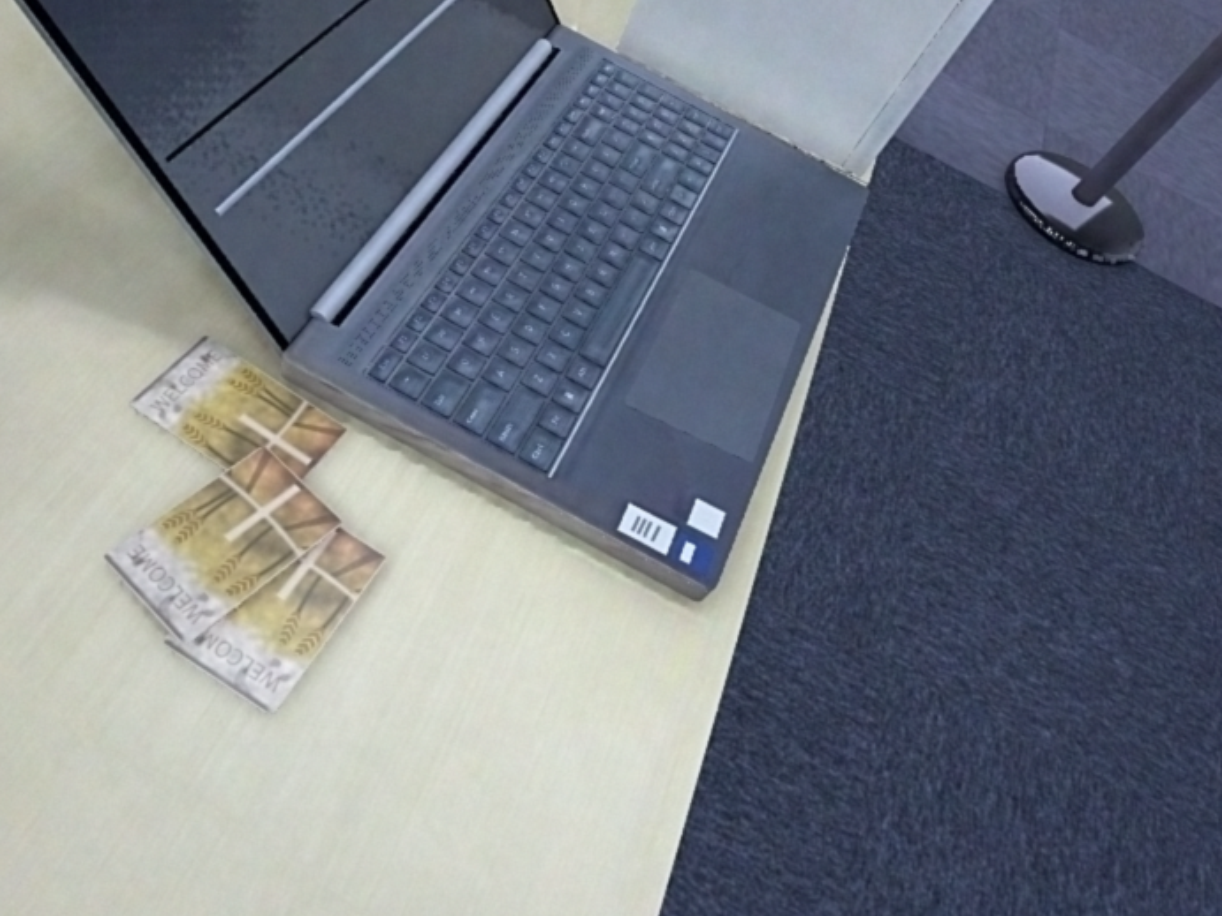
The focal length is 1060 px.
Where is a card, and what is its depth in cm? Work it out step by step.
Position in the image: (255, 632)
Edge pixels: (216, 680), (315, 544)
Size in the image = sqrt((315 - 216)^2 + (680 - 544)^2) = 168 px
Real size: about 7.1 cm
Depth = focal length * real size / size in the image = 1060 * 7.1 / 168 = 44.8 cm
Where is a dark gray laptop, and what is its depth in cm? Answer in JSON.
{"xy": [499, 195], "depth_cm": 61.5}
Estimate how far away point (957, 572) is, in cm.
156.6
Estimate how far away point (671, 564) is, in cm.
49.9
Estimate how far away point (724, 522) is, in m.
0.523
